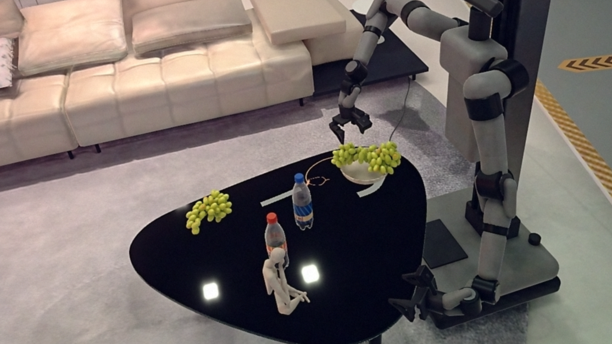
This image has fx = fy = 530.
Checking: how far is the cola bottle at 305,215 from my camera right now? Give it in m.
1.82
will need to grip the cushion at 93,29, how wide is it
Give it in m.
0.63
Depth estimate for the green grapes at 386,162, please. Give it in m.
2.00
